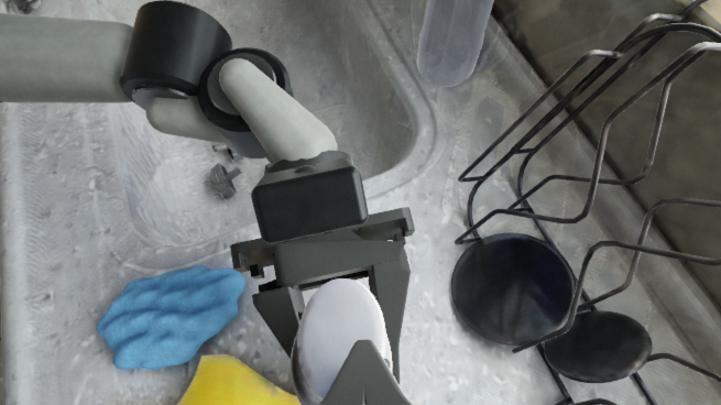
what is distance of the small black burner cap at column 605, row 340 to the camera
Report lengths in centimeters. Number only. 31.0
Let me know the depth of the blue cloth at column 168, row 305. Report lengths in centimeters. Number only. 33.7
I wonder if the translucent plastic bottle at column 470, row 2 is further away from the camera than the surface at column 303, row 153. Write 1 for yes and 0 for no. 1
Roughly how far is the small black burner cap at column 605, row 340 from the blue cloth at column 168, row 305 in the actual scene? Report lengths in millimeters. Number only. 335
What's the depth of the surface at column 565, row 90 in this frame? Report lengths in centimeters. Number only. 41.9
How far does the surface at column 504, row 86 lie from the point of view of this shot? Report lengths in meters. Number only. 0.461
